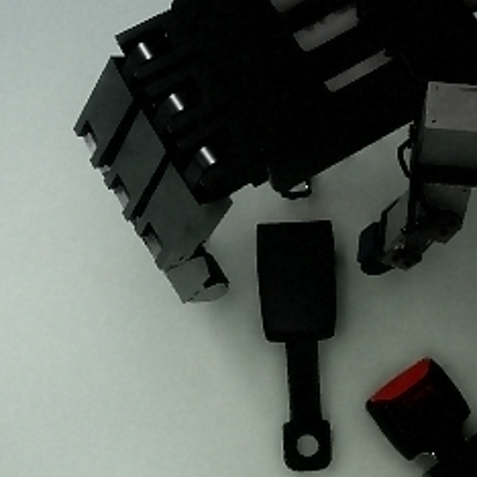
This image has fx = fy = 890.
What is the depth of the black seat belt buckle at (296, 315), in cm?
56.3
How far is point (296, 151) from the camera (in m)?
0.407
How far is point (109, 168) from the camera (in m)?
0.472
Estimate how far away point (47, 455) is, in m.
0.552
